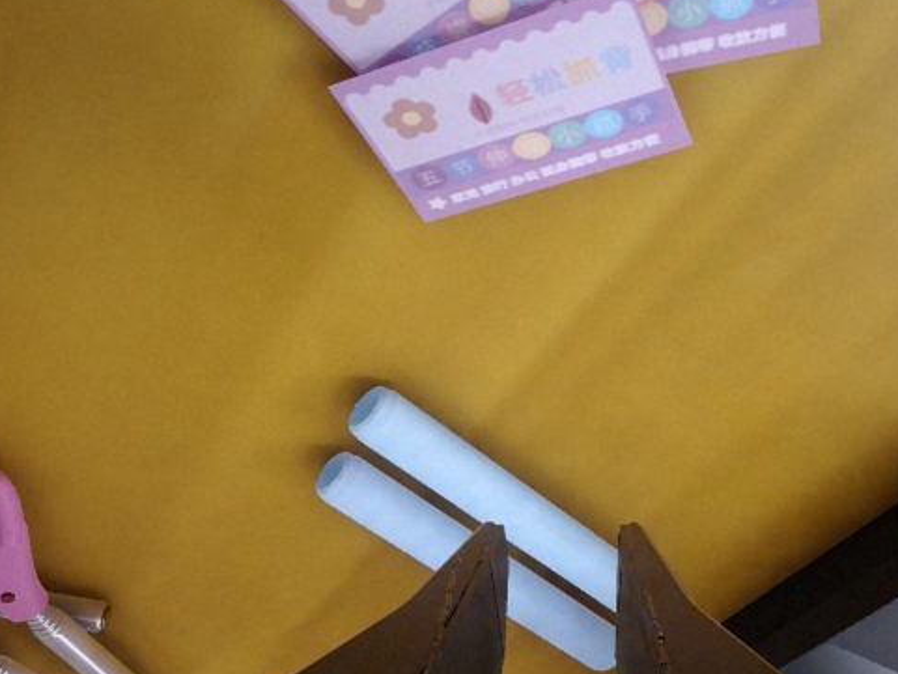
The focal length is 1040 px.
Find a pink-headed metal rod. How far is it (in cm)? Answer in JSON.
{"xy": [0, 544], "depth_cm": 26.0}
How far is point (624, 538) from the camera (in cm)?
13.7
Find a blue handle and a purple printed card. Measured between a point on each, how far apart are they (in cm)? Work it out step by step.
Blue handle: at (400, 516), depth: about 25.0 cm
Purple printed card: at (482, 116), depth: about 17.8 cm
Offset across the image: about 8.1 cm
Depth offset = 25.0 - 17.8 = 7.2 cm
Straight-line distance = sqrt(offset across the image^2 + depth offset^2) = sqrt(8.1^2 + 7.2^2) = 10.8 cm
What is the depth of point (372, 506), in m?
0.246
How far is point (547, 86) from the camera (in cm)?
17.3
